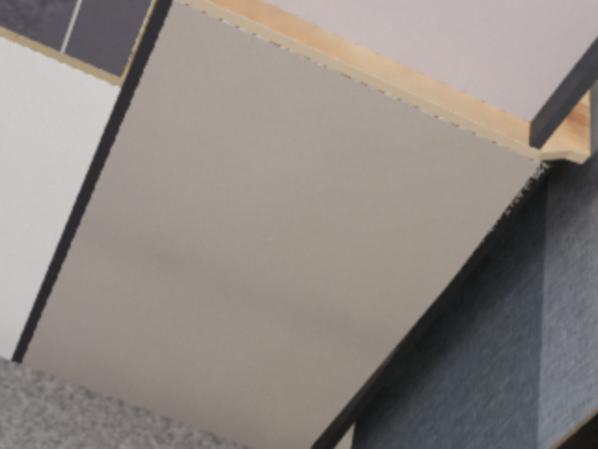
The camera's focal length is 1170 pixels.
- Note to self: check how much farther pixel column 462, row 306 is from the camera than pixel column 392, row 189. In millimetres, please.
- 188 millimeters
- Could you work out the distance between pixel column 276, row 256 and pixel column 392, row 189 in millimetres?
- 157 millimeters
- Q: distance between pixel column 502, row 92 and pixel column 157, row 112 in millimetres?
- 305 millimeters
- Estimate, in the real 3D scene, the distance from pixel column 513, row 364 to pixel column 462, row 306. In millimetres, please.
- 197 millimeters
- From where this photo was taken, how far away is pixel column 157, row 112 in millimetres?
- 1052 millimeters
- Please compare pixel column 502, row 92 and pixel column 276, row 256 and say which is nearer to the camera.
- pixel column 502, row 92
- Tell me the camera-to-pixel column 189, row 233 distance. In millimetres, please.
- 1163 millimeters
